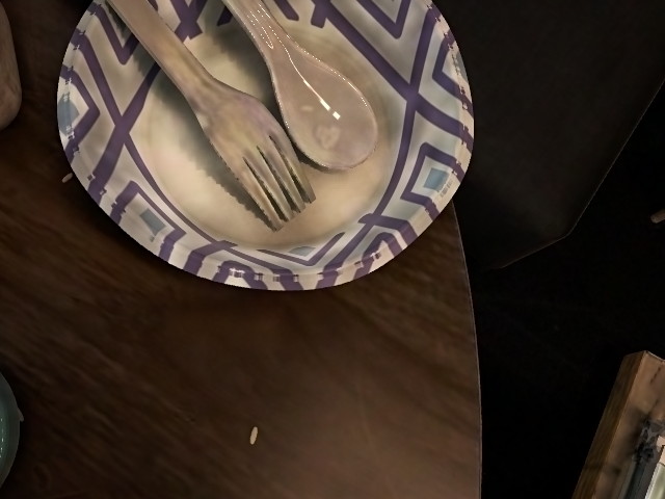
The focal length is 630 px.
> Checking: how far is the fork @ <243, 123> from pixel <24, 197> (mm)? Don't use digits.
ninety-one millimetres
> i need the depth for pixel <24, 197>
Measure in mm. Don't use digits.
two hundred forty-three millimetres
> Could you check if the fork @ <243, 123> is closer to the camera than 110 millimetres?
no
> Could you figure out which of pixel <475, 136> and pixel <309, 246> is farther away?
pixel <475, 136>
> Is pixel <342, 450> further away from the camera than pixel <548, 165>?
no
